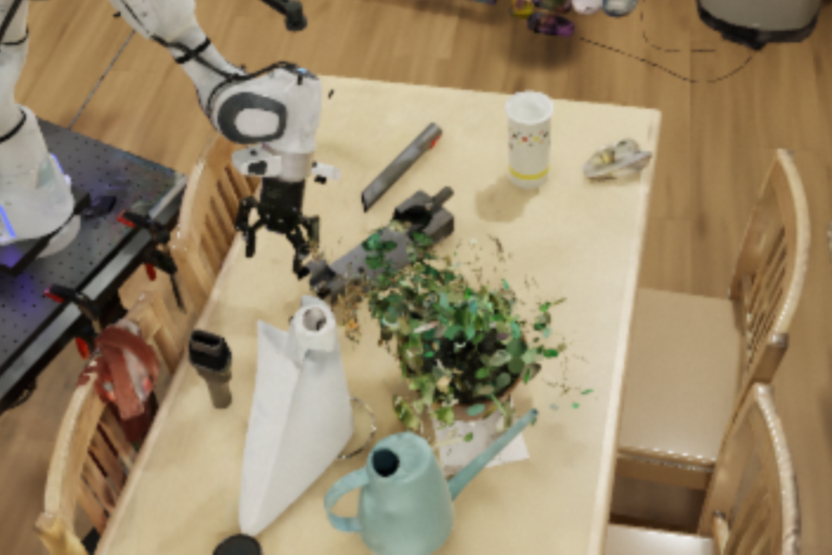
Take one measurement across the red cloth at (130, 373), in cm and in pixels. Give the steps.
True span ≈ 11.5 cm
Endpoints: (101, 401), (155, 351)
Apparent span = √((155 - 101)² + (401 - 351)²) = 74 px
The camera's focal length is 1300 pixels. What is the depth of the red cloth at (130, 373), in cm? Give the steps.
Distance from the camera = focal length · true span / apparent span = 1300 · 11.5 / 74 = 202.0 cm
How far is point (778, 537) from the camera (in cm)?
181.6
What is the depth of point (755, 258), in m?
2.541
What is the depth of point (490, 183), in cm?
250.3
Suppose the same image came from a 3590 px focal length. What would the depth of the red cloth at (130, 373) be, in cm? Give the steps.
Distance from the camera = focal length · true span / apparent span = 3590 · 11.5 / 74 = 557.9 cm
